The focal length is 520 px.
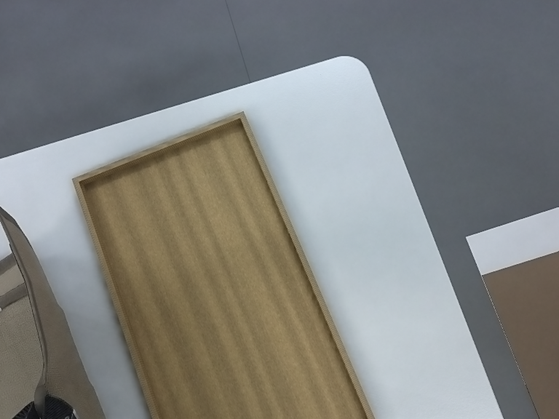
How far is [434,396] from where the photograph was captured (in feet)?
2.21

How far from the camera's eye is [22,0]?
1746 mm

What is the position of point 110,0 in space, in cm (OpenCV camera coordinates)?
(-56.9, -70.3, 173.4)

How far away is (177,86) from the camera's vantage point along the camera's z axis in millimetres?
1653

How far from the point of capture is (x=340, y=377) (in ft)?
2.21

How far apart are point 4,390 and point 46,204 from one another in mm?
255

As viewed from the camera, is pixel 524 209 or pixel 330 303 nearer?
pixel 330 303

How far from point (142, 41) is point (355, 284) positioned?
4.287 feet

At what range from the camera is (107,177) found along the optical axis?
0.74 m

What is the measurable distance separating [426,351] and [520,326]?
0.91 m

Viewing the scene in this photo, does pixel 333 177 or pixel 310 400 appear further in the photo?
pixel 333 177

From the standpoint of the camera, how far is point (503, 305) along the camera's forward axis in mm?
1458

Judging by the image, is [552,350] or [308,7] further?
[308,7]

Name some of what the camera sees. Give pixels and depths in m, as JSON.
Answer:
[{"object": "wooden tray", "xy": [153, 407], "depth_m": 0.656}]

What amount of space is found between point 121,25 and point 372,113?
1.25 m

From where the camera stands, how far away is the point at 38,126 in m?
1.64

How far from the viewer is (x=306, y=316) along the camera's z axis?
69.3 cm

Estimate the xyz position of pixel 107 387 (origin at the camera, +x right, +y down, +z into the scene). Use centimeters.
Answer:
(-22.9, 23.7, 68.6)
